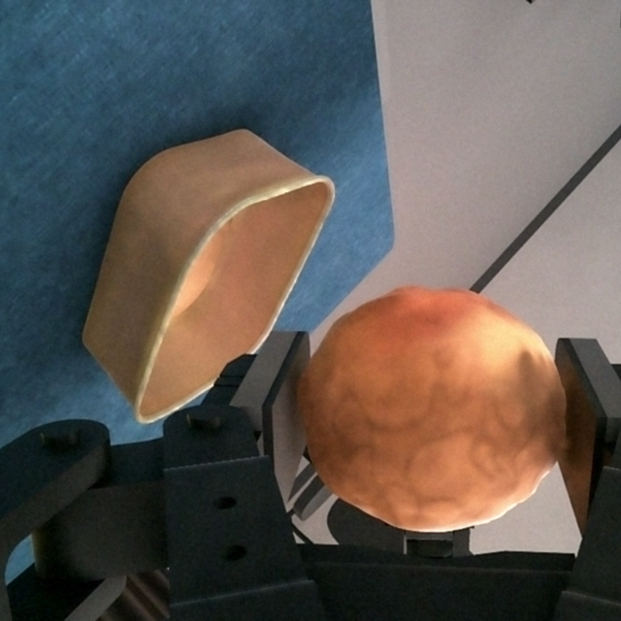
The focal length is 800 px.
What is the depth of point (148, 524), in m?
0.109
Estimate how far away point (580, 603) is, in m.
0.066
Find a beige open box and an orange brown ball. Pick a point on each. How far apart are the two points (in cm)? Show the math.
Beige open box: pixel (194, 291), depth ≈ 52.0 cm
Orange brown ball: pixel (410, 442), depth ≈ 12.6 cm
Offset across the image ≈ 13.4 cm
Depth offset = 52.0 − 12.6 = 39.4 cm
Straight-line distance = √(offset across the image² + depth offset²) = √(13.4² + 39.4²) = 41.6 cm
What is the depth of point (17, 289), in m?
0.376
